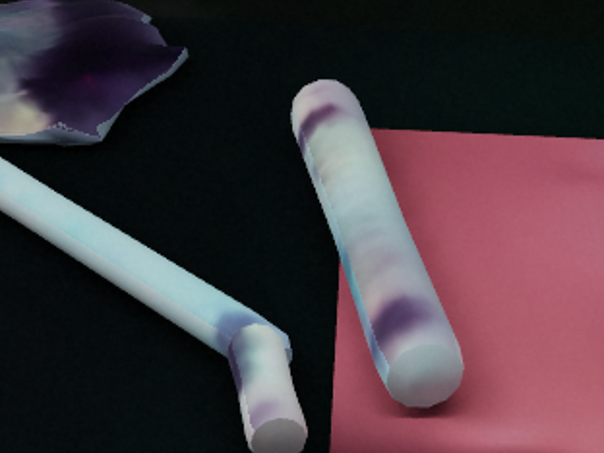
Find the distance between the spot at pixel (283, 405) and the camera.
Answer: The spot at pixel (283, 405) appears at a camera distance of 73.9 cm.
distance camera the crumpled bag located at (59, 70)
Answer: The depth of the crumpled bag located at (59, 70) is 95.5 cm.
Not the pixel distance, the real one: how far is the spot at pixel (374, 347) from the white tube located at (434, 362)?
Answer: In the real scene, the spot at pixel (374, 347) and the white tube located at (434, 362) are separated by 2.7 cm, point to point.
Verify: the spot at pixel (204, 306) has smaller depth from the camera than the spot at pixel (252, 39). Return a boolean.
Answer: True
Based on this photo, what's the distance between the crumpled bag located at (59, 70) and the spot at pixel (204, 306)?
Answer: A string stretched from the crumpled bag located at (59, 70) to the spot at pixel (204, 306) would measure 20.3 cm.
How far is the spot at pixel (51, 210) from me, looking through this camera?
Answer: The photo places the spot at pixel (51, 210) at a depth of 85.0 cm.
